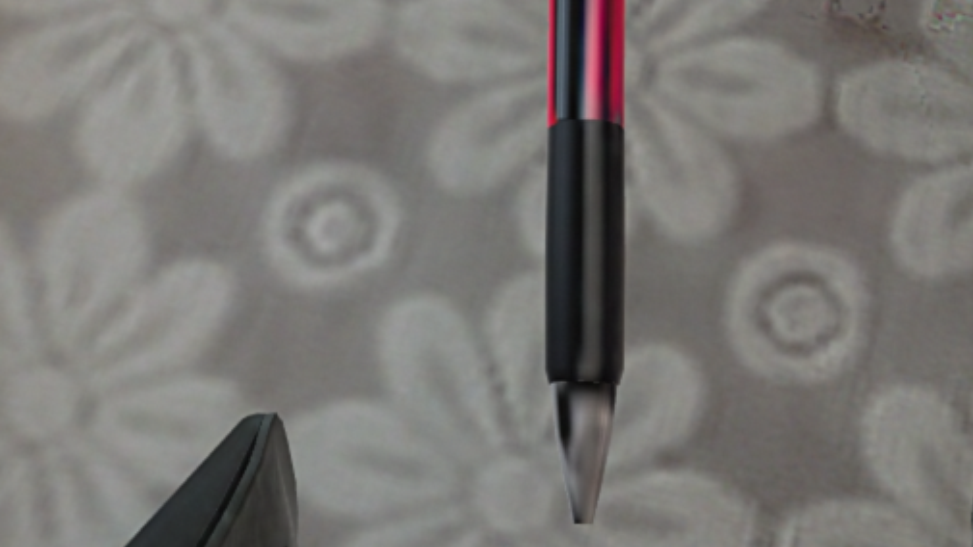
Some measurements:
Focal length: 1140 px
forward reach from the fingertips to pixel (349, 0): 6.6 in
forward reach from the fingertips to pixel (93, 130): 5.6 in
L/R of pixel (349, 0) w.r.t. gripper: Left
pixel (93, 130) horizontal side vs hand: Left
